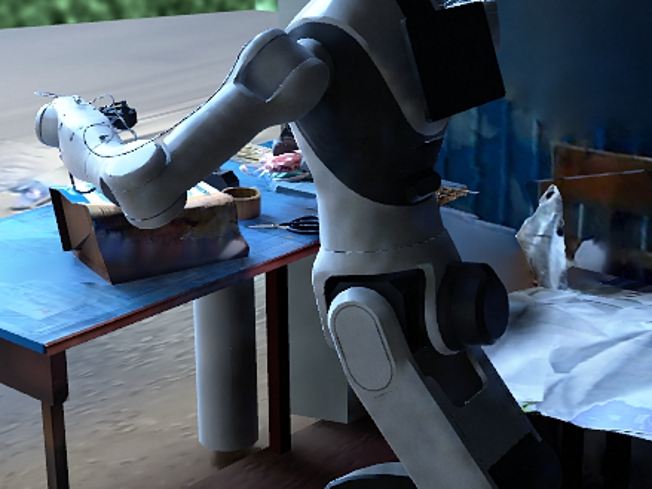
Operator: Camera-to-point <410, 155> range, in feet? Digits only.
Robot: 8.1
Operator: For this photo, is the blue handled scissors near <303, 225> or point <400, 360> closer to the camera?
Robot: point <400, 360>
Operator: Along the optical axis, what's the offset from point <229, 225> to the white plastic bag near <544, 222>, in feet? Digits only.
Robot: 1.6
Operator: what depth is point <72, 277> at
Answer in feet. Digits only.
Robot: 8.9
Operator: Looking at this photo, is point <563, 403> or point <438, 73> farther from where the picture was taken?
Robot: point <563, 403>
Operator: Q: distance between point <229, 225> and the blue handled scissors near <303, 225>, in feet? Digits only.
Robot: 0.9
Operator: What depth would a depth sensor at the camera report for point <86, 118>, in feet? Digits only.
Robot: 7.8
